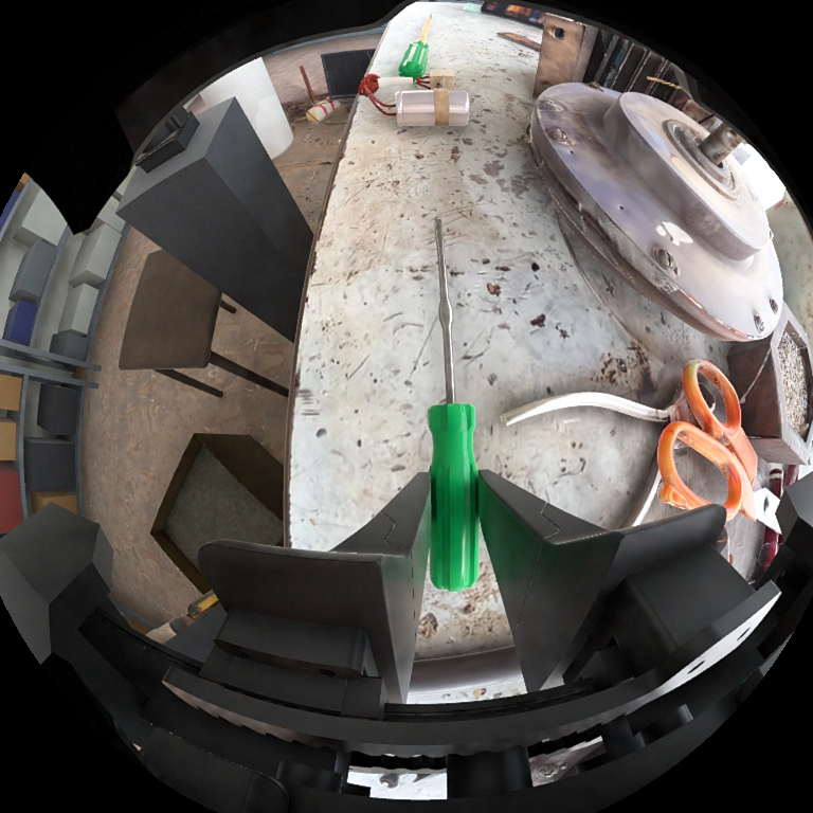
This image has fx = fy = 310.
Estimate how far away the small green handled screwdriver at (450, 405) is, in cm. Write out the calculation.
True span ≈ 1.4 cm
Edges: (430, 405), (473, 405)
Span in the image = 473 - 430 = 43 px
Distance from the camera = focal length · true span / span in the image = 310 · 1.4 / 43 = 10.1 cm
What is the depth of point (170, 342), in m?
0.53
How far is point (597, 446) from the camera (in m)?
0.13
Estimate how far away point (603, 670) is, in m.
0.03
